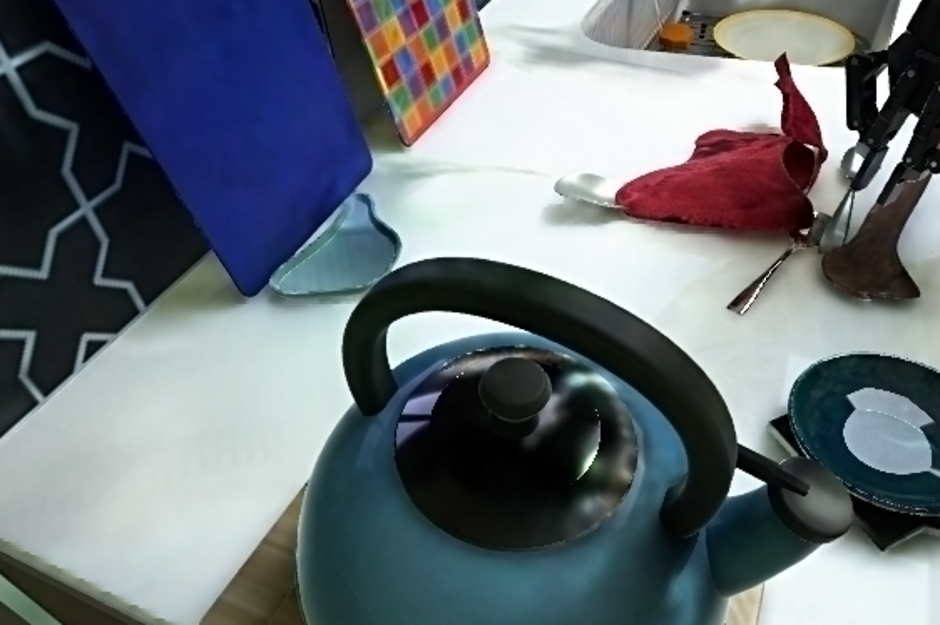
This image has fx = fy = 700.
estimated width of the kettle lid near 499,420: 0.10m
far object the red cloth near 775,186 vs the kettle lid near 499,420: The red cloth
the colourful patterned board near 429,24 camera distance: 0.78m
